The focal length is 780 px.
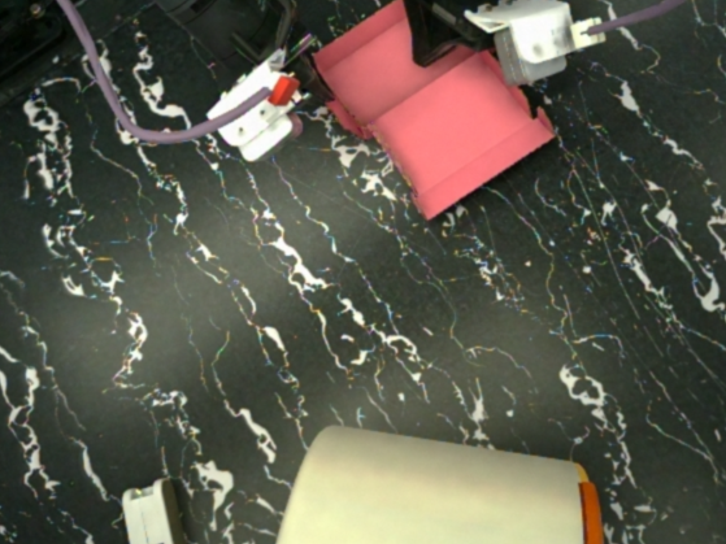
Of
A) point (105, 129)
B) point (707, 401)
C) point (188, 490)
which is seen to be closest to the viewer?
point (707, 401)

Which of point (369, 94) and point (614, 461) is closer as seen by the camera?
point (614, 461)

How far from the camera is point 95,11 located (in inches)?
30.14

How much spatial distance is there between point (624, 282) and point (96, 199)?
0.479 m

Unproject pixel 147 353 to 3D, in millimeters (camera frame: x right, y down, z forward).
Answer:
(-193, 73, 701)

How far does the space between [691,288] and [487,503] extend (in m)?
0.309

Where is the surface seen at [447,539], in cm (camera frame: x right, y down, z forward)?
(4.5, 14.4, 42.5)

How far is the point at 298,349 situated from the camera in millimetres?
684

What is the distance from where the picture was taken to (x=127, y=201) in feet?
2.383

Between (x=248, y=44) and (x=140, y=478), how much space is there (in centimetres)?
38.4

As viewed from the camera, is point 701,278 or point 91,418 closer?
point 701,278

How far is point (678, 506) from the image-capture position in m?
0.624

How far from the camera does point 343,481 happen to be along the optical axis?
17.94 inches

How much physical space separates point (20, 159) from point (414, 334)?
0.414 meters

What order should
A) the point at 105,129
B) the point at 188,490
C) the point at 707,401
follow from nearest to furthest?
the point at 707,401
the point at 188,490
the point at 105,129

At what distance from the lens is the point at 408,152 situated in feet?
2.183

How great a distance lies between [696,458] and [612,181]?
0.236 metres

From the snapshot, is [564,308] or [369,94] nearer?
[564,308]

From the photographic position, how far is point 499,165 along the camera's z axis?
645mm

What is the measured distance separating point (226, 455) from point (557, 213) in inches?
13.88

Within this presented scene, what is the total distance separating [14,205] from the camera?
2.430 feet

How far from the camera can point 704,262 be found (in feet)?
2.135

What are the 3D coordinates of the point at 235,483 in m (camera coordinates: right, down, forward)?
(-0.109, 0.181, 0.672)
